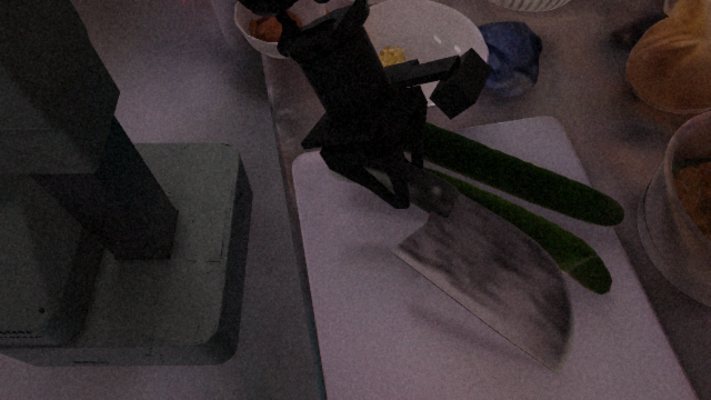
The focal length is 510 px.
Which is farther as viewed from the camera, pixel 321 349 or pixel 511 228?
pixel 321 349

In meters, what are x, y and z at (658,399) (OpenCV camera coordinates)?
(0.269, 0.177, 0.449)

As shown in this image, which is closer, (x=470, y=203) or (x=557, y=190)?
(x=470, y=203)

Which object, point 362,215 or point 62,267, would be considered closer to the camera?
point 362,215

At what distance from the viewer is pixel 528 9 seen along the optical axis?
2.185 feet

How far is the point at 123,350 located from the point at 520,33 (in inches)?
37.12

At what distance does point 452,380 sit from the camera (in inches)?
18.00

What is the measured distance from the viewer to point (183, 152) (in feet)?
4.056

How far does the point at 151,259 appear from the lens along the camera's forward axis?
43.36 inches

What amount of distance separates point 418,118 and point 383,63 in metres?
0.247

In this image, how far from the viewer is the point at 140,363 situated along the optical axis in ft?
3.769

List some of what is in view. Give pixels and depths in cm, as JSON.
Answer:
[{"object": "blue cloth bag", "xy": [504, 49], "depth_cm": 60.7}, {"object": "cleaver", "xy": [457, 223], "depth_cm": 43.7}, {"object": "green cucumber", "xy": [523, 173], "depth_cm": 52.4}]

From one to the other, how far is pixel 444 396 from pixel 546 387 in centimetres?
9.2

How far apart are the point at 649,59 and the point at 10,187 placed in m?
1.012

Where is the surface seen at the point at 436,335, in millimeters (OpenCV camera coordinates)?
(76, 127, 477)

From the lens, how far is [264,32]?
636 mm

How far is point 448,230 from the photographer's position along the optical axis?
0.434 meters

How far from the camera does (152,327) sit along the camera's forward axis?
3.368 ft
